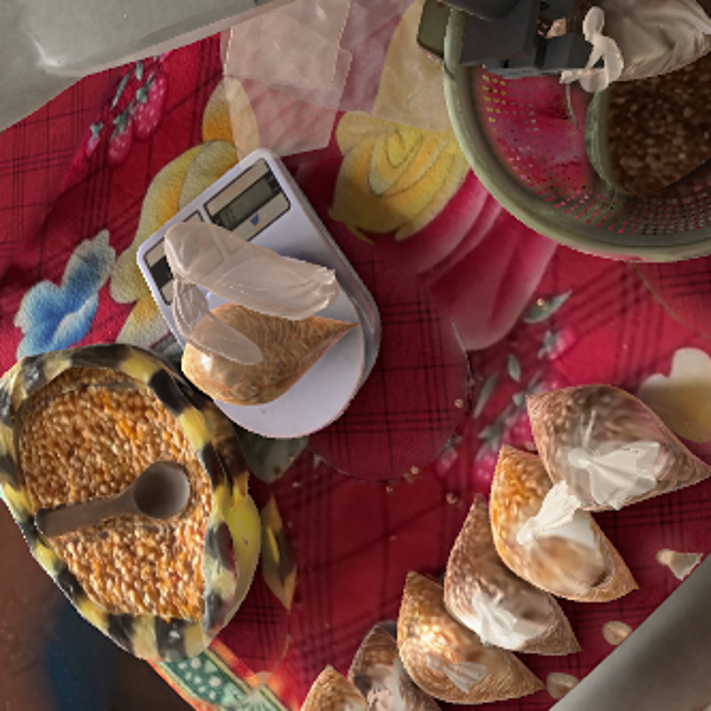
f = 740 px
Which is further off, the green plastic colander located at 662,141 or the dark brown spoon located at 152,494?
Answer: the dark brown spoon
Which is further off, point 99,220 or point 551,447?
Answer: point 99,220
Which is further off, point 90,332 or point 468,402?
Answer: point 90,332
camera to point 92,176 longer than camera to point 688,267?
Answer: yes
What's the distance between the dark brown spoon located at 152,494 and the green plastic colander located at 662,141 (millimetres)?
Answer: 503 millimetres
